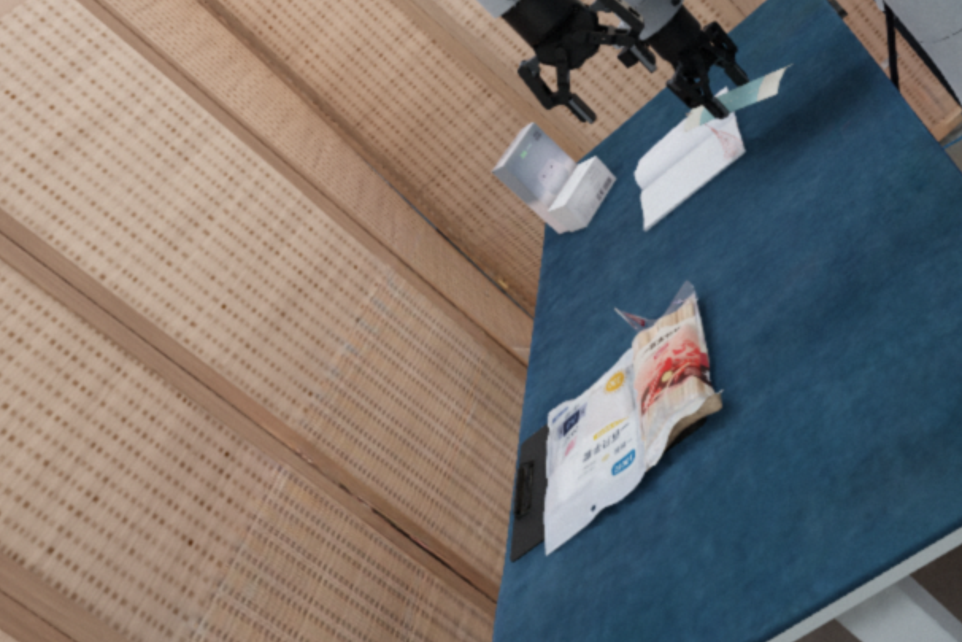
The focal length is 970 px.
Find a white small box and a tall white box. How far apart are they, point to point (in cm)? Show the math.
White small box: at (580, 193), depth ≈ 182.9 cm
Tall white box: at (532, 183), depth ≈ 184.4 cm
Offset across the image ≈ 9.3 cm
Depth offset = 184.4 − 182.9 = 1.5 cm
Total distance = √(offset across the image² + depth offset²) = √(9.3² + 1.5²) = 9.4 cm
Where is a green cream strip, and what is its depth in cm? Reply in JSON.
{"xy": [770, 88], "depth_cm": 136.8}
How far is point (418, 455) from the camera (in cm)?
195.2
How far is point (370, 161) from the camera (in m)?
2.547
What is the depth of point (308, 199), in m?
2.018
